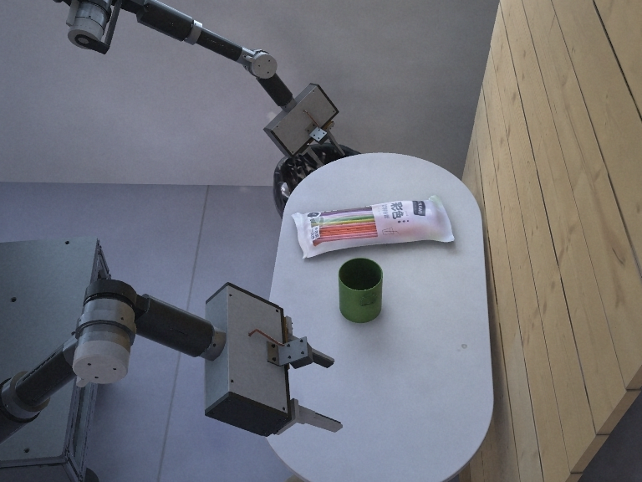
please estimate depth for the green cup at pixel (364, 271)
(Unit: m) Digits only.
1.48
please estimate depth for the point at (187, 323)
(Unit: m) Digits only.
0.86
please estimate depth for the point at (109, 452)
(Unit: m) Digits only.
1.78
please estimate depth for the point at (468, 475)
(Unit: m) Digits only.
1.60
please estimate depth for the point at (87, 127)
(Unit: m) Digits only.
2.22
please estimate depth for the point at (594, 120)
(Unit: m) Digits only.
1.05
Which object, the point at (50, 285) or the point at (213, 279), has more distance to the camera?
point at (213, 279)
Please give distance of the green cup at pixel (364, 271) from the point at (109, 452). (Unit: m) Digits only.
0.73
